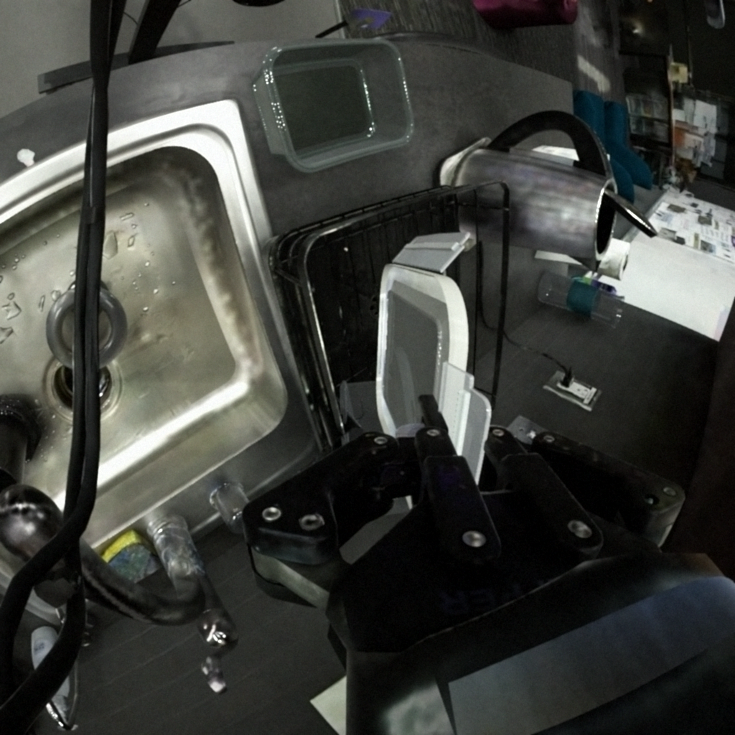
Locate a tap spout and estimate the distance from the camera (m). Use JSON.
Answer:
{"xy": [136, 602], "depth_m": 0.188}

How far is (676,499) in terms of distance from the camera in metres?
0.08

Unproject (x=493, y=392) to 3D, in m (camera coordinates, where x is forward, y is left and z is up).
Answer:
(0.600, -0.215, -0.042)

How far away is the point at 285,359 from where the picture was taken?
440mm

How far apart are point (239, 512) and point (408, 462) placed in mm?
372

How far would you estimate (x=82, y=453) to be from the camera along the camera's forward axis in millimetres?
95

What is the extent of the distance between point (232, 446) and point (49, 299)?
30.8 cm

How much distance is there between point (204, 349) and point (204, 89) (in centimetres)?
34.5

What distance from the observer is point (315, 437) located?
52.6 cm

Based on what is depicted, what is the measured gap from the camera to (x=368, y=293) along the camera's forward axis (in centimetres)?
45.4

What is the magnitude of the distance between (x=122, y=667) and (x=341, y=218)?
688mm

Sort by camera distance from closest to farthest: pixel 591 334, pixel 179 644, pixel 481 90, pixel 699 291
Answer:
pixel 179 644, pixel 481 90, pixel 591 334, pixel 699 291

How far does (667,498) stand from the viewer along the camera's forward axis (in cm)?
7.7

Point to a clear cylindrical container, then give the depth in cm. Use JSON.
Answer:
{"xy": [581, 293], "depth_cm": 77.3}

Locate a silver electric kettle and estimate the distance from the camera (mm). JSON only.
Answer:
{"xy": [547, 222], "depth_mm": 408}

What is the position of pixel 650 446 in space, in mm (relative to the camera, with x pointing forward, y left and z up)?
(510, -506, -140)

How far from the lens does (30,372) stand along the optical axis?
32.6cm

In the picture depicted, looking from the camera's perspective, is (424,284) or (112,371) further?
(112,371)

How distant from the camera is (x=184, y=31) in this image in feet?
2.27

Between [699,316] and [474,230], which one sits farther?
[699,316]
